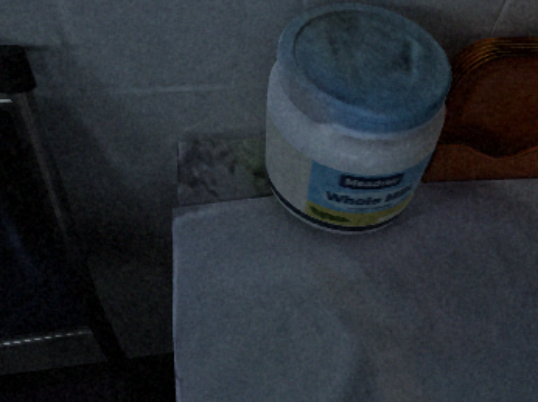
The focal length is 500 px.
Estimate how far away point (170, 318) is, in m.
1.011
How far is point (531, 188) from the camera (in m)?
0.595
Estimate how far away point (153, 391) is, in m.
0.942
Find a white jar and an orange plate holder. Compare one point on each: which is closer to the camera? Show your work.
White jar: pixel (331, 190), depth ~ 45.2 cm
Orange plate holder: pixel (526, 163), depth ~ 57.1 cm
Depths: 45.2 < 57.1
Closer: white jar
